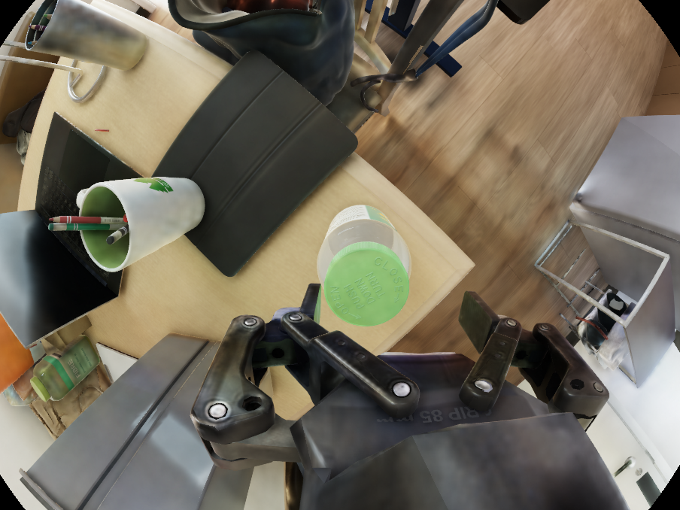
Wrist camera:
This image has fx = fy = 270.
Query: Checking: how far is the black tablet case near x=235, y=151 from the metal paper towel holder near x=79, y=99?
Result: About 37.1 centimetres.
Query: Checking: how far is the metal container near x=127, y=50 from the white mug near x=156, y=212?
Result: About 29.2 centimetres.
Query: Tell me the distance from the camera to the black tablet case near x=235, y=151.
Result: About 30.7 centimetres.
